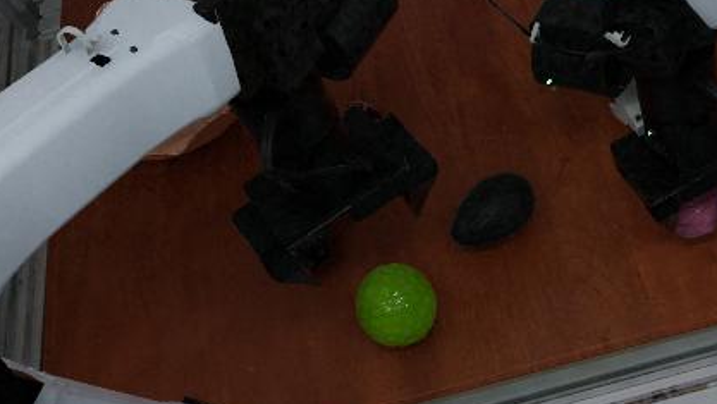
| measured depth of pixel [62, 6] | 49 inches |
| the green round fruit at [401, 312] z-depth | 30 inches |
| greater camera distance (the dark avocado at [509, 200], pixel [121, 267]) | pixel [121, 267] |
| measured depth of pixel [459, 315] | 32 inches |
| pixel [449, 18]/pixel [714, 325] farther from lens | pixel [449, 18] |
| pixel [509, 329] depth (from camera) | 31 inches |
